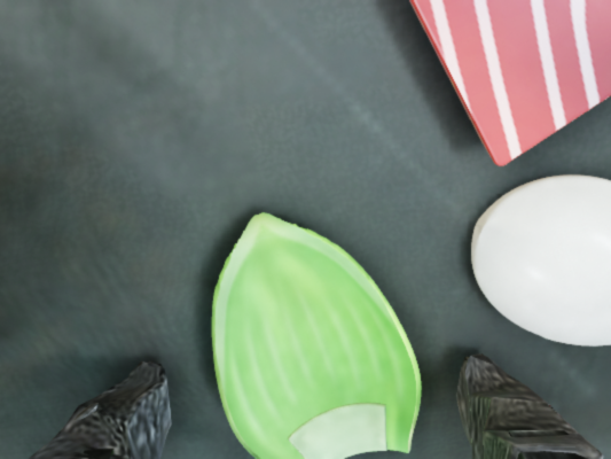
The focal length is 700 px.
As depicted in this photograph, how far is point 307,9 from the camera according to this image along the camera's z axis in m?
0.103

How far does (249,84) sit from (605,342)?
7.4 cm

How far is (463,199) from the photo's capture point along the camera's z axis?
0.116m

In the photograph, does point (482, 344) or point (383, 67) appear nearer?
point (383, 67)

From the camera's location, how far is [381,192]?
0.116 m

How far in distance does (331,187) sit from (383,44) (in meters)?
0.025

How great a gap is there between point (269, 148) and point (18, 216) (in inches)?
1.75

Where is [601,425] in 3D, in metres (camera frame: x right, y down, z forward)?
(0.058, 0.039, 0.138)

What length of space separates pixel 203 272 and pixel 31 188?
3.2cm

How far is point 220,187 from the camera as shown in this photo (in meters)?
0.116

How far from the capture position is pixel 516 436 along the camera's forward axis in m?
0.107

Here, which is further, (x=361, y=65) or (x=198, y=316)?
(x=198, y=316)

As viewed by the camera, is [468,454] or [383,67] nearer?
[383,67]

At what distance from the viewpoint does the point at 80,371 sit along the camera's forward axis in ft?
0.440

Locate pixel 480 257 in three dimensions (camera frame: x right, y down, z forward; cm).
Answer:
(2.9, 0.5, 11.6)

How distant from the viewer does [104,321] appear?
129 mm

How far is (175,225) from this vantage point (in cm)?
12.0
